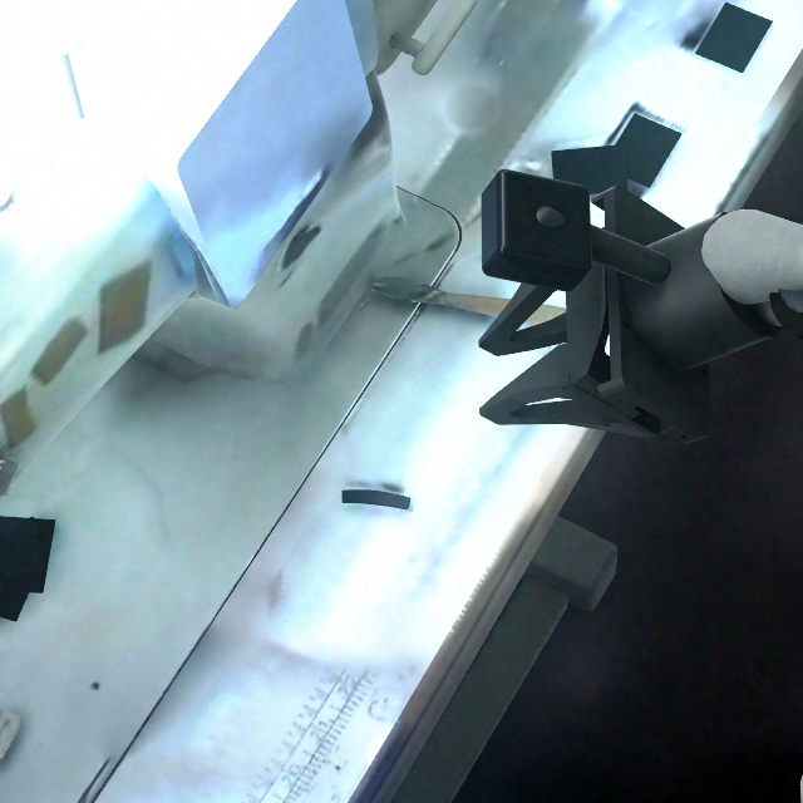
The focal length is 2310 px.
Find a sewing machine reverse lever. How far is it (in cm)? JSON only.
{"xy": [434, 44], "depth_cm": 109.0}
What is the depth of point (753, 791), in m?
1.823
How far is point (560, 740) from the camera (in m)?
1.849
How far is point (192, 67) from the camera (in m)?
0.941
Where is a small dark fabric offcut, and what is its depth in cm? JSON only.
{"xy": [388, 499], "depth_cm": 111.6}
